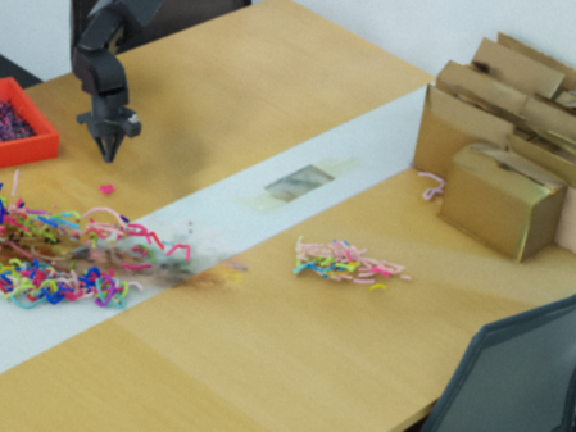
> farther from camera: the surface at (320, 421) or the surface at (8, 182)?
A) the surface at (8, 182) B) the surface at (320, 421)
A)
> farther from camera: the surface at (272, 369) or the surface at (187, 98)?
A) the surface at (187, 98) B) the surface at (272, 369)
A)
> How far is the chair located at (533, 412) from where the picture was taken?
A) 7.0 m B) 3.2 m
B)
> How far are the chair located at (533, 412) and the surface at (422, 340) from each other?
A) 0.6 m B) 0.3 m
B)
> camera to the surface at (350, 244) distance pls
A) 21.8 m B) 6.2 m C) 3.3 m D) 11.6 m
C)
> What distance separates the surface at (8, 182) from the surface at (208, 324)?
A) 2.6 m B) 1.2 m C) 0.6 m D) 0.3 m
C)
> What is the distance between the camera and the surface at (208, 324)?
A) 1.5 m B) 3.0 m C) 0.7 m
B)
